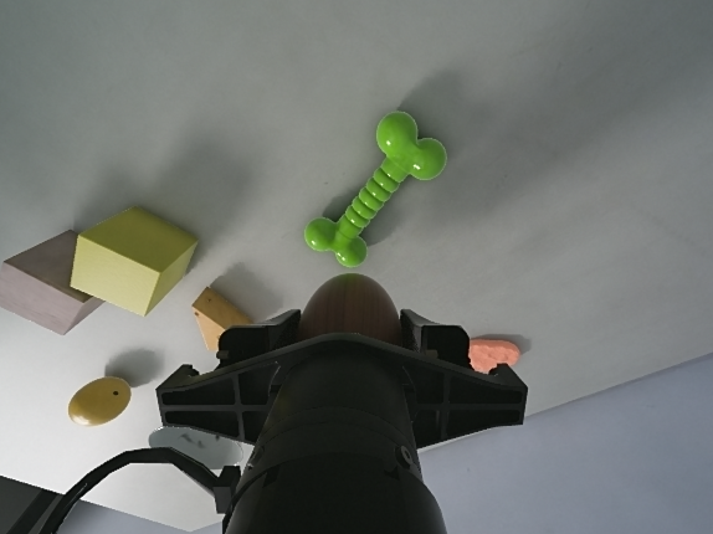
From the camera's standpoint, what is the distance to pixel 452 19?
7.13 inches

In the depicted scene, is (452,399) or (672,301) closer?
(452,399)

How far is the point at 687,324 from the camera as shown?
32.0 centimetres

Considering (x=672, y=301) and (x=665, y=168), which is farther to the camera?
(x=672, y=301)

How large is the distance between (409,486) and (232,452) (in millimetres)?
479

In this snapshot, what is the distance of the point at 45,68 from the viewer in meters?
0.205

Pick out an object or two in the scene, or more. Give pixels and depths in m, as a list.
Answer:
- yellow cube (138,280): 0.231 m
- green toy bone (400,124): 0.191 m
- yellow fruit (111,395): 0.365 m

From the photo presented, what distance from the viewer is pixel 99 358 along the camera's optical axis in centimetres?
38.1

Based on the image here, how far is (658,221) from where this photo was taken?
0.253 metres

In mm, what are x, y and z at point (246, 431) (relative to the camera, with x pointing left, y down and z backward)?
(51, 76, -131)

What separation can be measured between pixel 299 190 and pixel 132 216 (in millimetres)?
149

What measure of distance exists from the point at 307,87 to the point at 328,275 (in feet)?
0.553

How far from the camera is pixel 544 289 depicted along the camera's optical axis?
0.299 metres

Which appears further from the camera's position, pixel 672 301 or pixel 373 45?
pixel 672 301

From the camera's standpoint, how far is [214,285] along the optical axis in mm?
308

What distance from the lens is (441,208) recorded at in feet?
0.827

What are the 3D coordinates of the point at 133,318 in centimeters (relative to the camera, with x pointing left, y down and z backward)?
(26.6, 6.1, -33.9)

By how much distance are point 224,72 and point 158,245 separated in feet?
0.488
